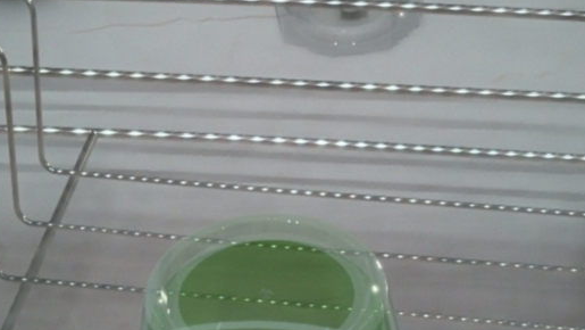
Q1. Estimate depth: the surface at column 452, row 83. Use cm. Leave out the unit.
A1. 71.4

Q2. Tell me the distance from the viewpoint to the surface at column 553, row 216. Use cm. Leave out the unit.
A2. 64.0

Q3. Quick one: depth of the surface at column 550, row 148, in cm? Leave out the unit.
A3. 67.4

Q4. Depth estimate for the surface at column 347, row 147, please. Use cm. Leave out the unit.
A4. 63.1

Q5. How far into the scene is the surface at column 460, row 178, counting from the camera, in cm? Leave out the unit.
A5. 66.3

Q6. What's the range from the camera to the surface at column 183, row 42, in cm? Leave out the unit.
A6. 75.4

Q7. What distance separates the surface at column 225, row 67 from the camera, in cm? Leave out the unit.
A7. 73.6

